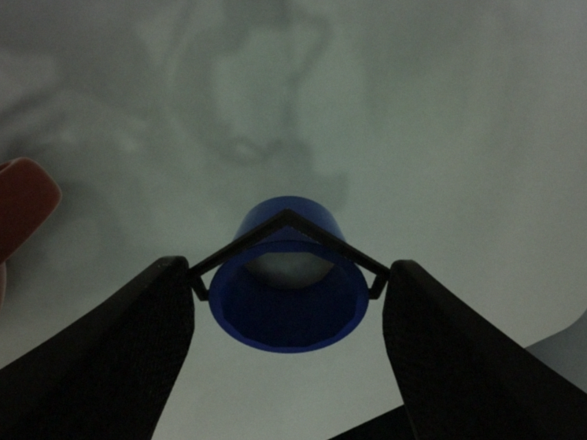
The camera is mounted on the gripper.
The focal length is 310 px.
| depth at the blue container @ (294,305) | 107 mm. |
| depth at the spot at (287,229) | 79 mm. |
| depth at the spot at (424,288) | 62 mm. |
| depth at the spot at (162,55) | 118 mm. |
